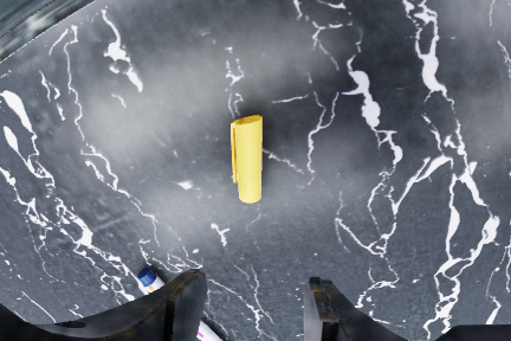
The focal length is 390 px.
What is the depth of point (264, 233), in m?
0.214
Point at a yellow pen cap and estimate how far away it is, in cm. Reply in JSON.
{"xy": [247, 165], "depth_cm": 17.5}
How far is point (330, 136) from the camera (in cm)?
18.1
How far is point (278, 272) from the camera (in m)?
0.231
